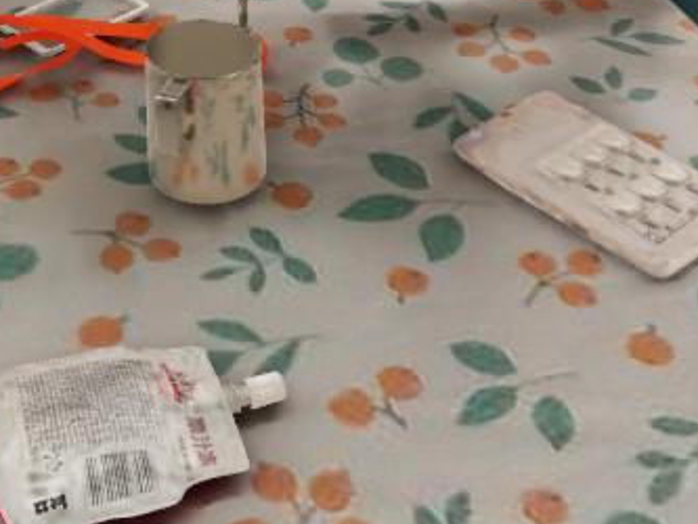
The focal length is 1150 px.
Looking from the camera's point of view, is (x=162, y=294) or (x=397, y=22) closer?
(x=162, y=294)

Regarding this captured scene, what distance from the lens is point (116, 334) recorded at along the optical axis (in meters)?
0.591

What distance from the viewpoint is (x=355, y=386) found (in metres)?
0.572

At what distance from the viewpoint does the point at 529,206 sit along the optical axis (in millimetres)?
694

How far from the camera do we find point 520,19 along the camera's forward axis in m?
0.871

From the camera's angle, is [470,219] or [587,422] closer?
[587,422]

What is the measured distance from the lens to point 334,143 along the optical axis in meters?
0.733

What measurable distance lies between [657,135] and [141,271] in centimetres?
35.6

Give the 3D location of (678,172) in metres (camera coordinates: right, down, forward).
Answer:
(0.203, -0.055, 0.703)

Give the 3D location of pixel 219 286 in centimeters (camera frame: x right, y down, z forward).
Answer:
(-7.0, 1.3, 62.4)

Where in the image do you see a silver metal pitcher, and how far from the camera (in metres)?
(202,120), 0.637 metres

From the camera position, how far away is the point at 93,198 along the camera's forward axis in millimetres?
676

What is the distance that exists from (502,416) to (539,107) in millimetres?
269

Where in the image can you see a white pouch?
(61, 416)

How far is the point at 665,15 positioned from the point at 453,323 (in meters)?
0.405

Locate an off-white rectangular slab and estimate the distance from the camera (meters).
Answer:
[527,139], 0.729 meters

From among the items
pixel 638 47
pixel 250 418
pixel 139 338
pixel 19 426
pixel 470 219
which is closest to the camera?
pixel 19 426

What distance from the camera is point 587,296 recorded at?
63.3 centimetres

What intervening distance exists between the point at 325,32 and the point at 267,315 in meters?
0.303

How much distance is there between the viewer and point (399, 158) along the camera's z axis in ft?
2.377
